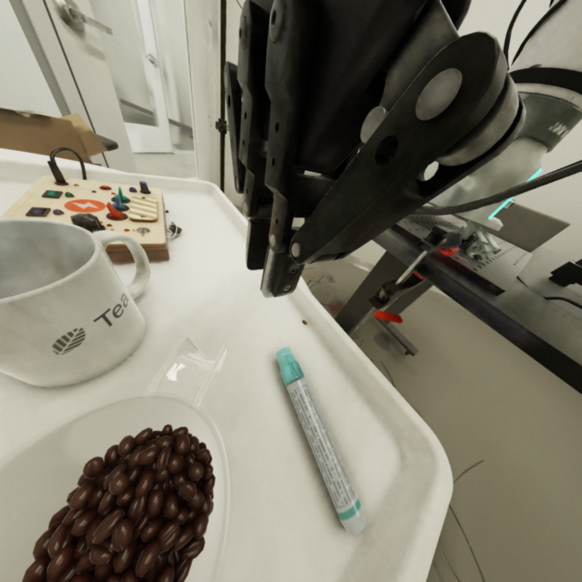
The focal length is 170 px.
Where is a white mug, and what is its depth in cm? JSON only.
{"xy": [67, 340], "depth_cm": 11.0}
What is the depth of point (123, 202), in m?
0.271
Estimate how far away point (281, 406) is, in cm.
16.5
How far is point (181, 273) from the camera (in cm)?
24.5
